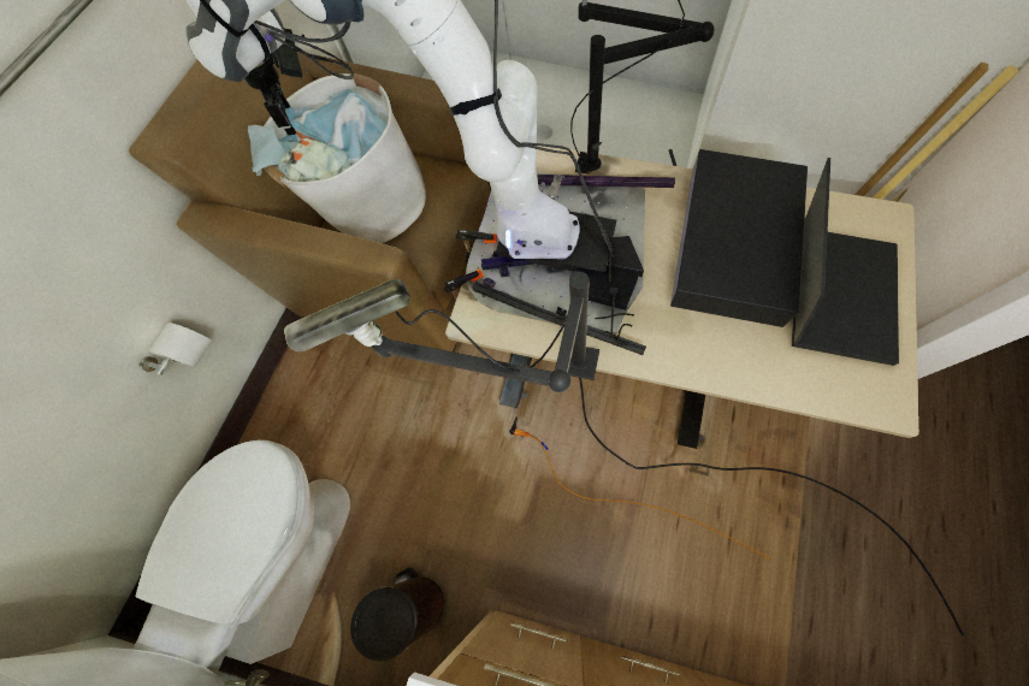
the black pedal bin @ <383, 638> overall length ... 34 cm.
the black pedal bin @ <383, 638> depth ... 129 cm.
object width the black pedal bin @ <383, 638> ... 21 cm.
